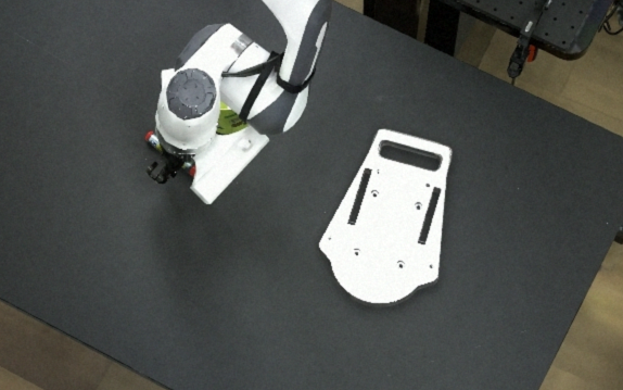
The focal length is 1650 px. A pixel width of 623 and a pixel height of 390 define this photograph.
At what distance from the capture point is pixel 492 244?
2.558m

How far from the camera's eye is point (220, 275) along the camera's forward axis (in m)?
2.546

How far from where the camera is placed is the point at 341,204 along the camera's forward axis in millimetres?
2564

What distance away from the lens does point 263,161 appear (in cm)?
261.5

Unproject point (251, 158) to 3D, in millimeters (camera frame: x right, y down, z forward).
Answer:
(-88, -54, 2418)

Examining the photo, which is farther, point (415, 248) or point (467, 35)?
point (467, 35)

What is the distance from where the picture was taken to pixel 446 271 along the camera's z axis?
254.4 cm

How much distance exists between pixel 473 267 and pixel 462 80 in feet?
1.041

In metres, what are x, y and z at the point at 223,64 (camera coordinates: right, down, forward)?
(-0.122, -0.179, 2.276)

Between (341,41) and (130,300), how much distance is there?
0.547m

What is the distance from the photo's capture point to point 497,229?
256.7 cm

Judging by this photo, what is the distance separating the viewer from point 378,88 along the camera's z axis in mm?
2658

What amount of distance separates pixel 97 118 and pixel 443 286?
24.21 inches

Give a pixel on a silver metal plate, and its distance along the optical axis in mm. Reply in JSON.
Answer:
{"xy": [383, 236], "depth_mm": 2544}

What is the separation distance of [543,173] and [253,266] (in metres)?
0.479

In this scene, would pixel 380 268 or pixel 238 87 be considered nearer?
pixel 238 87

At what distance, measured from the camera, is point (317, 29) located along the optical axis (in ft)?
7.183

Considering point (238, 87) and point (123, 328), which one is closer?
point (238, 87)
